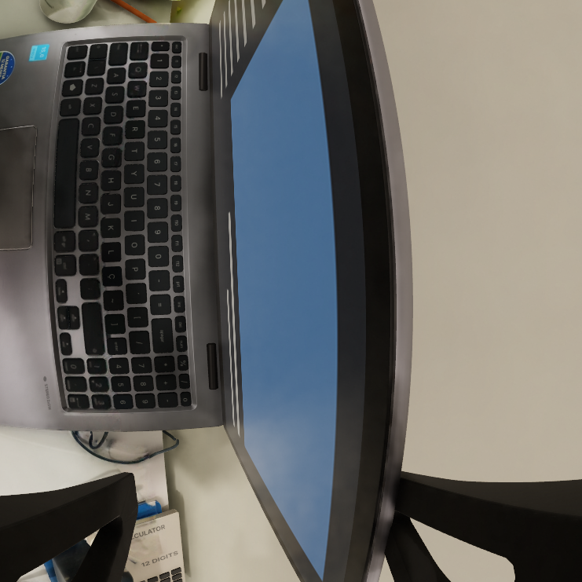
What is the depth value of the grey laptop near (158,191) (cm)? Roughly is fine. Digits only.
26
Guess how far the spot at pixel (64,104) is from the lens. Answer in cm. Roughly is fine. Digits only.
23
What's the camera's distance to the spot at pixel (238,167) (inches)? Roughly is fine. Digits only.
7
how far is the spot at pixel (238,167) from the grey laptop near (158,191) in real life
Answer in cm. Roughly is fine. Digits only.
11
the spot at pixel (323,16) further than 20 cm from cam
no
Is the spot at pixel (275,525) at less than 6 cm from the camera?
no
